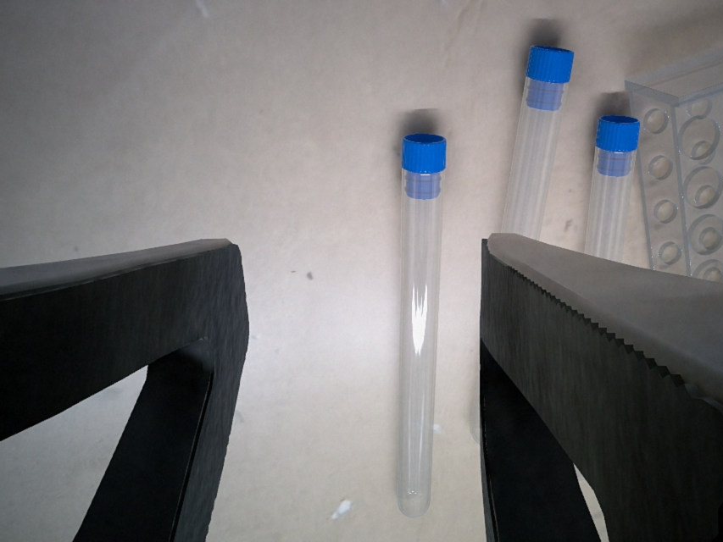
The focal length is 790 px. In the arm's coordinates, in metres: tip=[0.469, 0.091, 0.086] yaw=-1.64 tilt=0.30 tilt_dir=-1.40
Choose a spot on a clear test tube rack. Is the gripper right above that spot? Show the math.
Clear test tube rack: at (715, 115)
Going straight down, the gripper lands at: (245, 70)
Gap right in the picture ≈ 0.156 m
Gap up in the picture ≈ -0.017 m
Picture right, in the arm's axes = (cos(yaw), sin(yaw)) = (cos(-1.64), sin(-1.64)) = (-0.069, -0.998)
Picture up, in the arm's axes = (-sin(yaw), cos(yaw)) = (0.998, -0.069)
Move = gap right · picture right + gap up · picture up = 0.156 · (-0.069, -0.998) + (-0.017) · (0.998, -0.069) = (-0.028, -0.155) m
Target = tip + move = (0.469, 0.091) + (-0.028, -0.155) = (0.441, -0.064) m
Distance to move = √((-0.028)² + (-0.155)²) = 0.158 m
Lined up (within 0.02 m)? 0.158 ≥ 0.02, so no
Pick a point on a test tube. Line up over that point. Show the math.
Test tube: at (619, 183)
Going straight down, the gripper lands at: (245, 70)
Gap right in the picture ≈ 0.131 m
Gap up in the picture ≈ -0.044 m
Picture right, in the arm's axes = (cos(yaw), sin(yaw)) = (cos(-1.64), sin(-1.64)) = (-0.069, -0.998)
Picture up, in the arm's axes = (-sin(yaw), cos(yaw)) = (0.998, -0.069)
Move = gap right · picture right + gap up · picture up = 0.131 · (-0.069, -0.998) + (-0.044) · (0.998, -0.069) = (-0.053, -0.128) m
Target = tip + move = (0.469, 0.091) + (-0.053, -0.128) = (0.416, -0.037) m
Distance to move = √((-0.053)² + (-0.128)²) = 0.139 m
Lined up already (within 0.02 m)? 0.139 ≥ 0.02, so no
